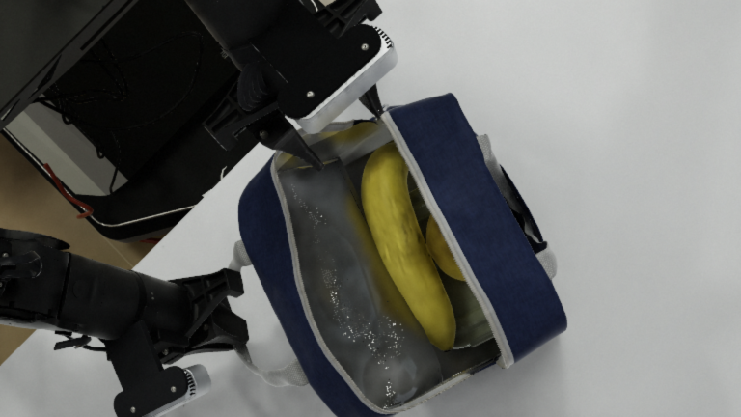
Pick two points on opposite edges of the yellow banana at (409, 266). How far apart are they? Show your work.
Real size ≈ 17.8 cm
Edges: (374, 150), (434, 345)
Size in the image = √((434 − 374)² + (345 − 150)²) = 204 px
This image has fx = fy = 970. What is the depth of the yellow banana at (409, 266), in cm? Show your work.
Distance from the camera = focal length × real size / size in the image = 970 × 17.8 / 204 = 84.6 cm
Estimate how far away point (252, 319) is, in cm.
92.6
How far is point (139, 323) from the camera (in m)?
0.74
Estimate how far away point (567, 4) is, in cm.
95.0
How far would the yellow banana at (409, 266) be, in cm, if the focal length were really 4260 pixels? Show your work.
Distance from the camera = focal length × real size / size in the image = 4260 × 17.8 / 204 = 371.7 cm
